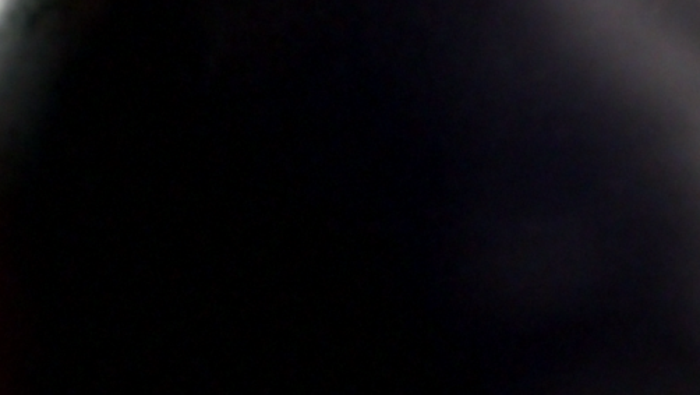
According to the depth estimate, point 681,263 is 4.6 centimetres from the camera.
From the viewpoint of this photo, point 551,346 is 4.5 centimetres away.
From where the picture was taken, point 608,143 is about 4.7 centimetres away.
